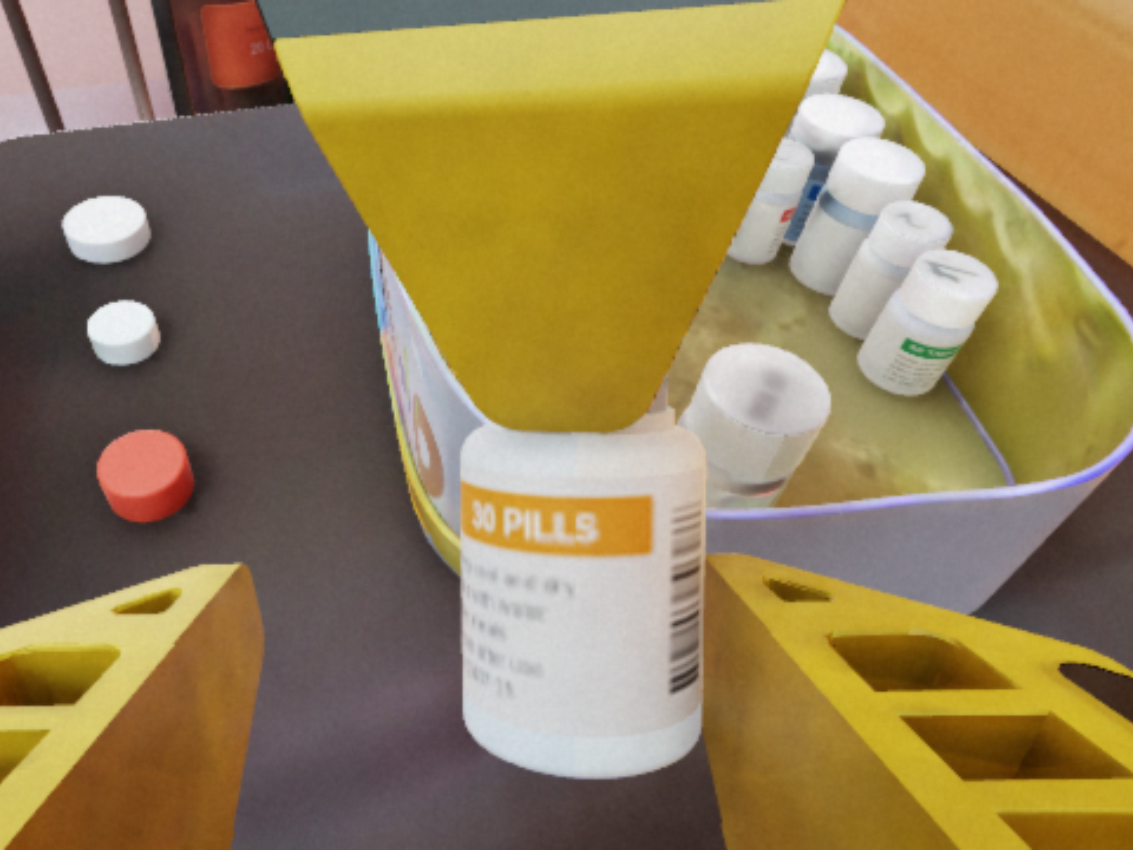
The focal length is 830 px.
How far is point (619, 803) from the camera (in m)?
0.22
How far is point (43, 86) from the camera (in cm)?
148.9
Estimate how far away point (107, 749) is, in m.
0.06
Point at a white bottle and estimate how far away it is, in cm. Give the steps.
Position in the image: (607, 539)
Opposite edges: (583, 432), (583, 778)
Size in the image = 778 - 432 = 346 px
Actual size ≈ 3.3 cm
Depth = focal length × actual size / size in the image = 830 × 3.3 / 346 = 7.9 cm
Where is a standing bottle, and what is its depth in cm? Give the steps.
Position in the image: (919, 343)
Opposite edges: (890, 297), (962, 346)
Size in the image = √((962 - 890)² + (346 - 297)²) = 87 px
Actual size ≈ 2.9 cm
Depth = focal length × actual size / size in the image = 830 × 2.9 / 87 = 27.7 cm
